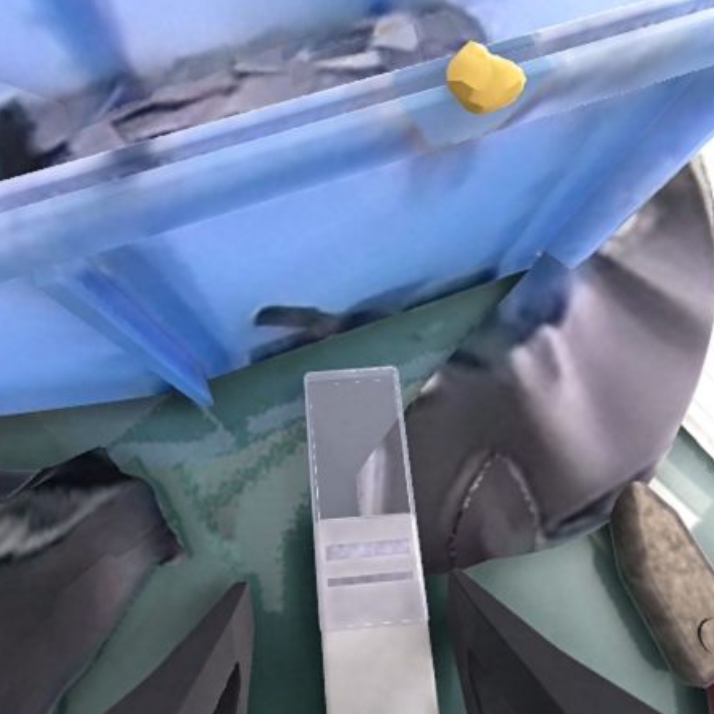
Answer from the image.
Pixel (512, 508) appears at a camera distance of 10 centimetres.
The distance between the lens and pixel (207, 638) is 7 centimetres.
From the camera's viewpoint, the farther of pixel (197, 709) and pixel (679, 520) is pixel (679, 520).
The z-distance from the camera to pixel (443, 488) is 10 centimetres.
